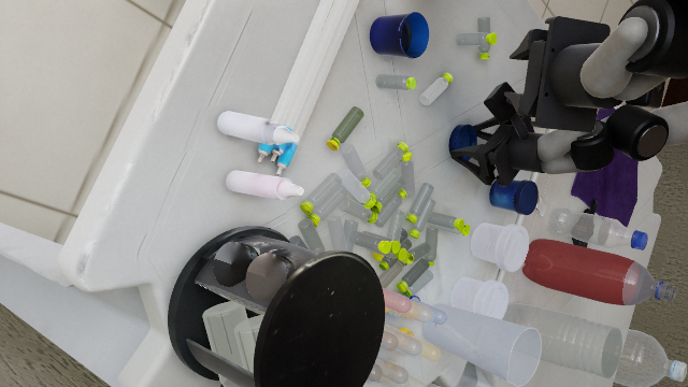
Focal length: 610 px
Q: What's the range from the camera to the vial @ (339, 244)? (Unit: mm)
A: 791 mm
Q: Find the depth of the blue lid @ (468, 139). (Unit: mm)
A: 991 mm
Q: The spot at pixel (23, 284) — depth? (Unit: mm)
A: 880 mm
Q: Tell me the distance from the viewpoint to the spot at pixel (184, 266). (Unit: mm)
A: 660 mm
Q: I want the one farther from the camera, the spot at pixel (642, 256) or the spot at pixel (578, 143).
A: the spot at pixel (642, 256)
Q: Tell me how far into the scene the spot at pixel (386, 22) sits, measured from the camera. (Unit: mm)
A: 777 mm
